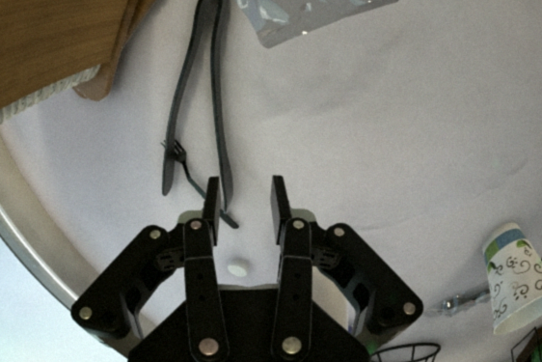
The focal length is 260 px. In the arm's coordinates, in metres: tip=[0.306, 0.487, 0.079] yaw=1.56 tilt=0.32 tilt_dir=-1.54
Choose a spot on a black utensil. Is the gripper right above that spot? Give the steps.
Black utensil: at (179, 156)
Spot straight below the gripper: (273, 130)
Offset right in the image ~ -0.098 m
Offset up in the image ~ -0.046 m
Image right, in the arm's axes = (cos(yaw), sin(yaw)) = (cos(1.56), sin(1.56)) = (0.011, 1.000)
Image up, in the arm's axes = (-sin(yaw), cos(yaw)) = (-1.000, 0.011)
Move = offset right * image right + offset up * image up = -0.098 * (0.011, 1.000) + (-0.046) * (-1.000, 0.011) = (0.045, -0.099) m
Goal = tip + move = (0.306, 0.487) + (0.045, -0.099) = (0.351, 0.388) m
Distance to move = sqrt(0.045**2 + (-0.099)**2) = 0.109 m
Lined up (within 0.02 m)? 0.109 >= 0.02, so no
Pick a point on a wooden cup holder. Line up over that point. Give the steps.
Wooden cup holder: at (54, 8)
Spot straight below the gripper: (273, 130)
Offset right in the image ~ -0.120 m
Offset up in the image ~ 0.117 m
Image right, in the arm's axes = (cos(yaw), sin(yaw)) = (cos(1.56), sin(1.56)) = (0.011, 1.000)
Image up, in the arm's axes = (-sin(yaw), cos(yaw)) = (-1.000, 0.011)
Move = offset right * image right + offset up * image up = -0.120 * (0.011, 1.000) + 0.117 * (-1.000, 0.011) = (-0.118, -0.119) m
Goal = tip + move = (0.306, 0.487) + (-0.118, -0.119) = (0.188, 0.368) m
Distance to move = sqrt((-0.118)**2 + (-0.119)**2) = 0.168 m
Already lined up (within 0.02 m)? 0.168 >= 0.02, so no
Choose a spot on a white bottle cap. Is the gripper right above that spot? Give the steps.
White bottle cap: at (239, 267)
Spot straight below the gripper: (273, 130)
Offset right in the image ~ -0.027 m
Offset up in the image ~ -0.205 m
Image right, in the arm's axes = (cos(yaw), sin(yaw)) = (cos(1.56), sin(1.56)) = (0.011, 1.000)
Image up, in the arm's axes = (-sin(yaw), cos(yaw)) = (-1.000, 0.011)
Move = offset right * image right + offset up * image up = -0.027 * (0.011, 1.000) + (-0.205) * (-1.000, 0.011) = (0.205, -0.029) m
Goal = tip + move = (0.306, 0.487) + (0.205, -0.029) = (0.511, 0.458) m
Distance to move = sqrt(0.205**2 + (-0.029)**2) = 0.207 m
Lined up (within 0.02 m)? 0.207 >= 0.02, so no
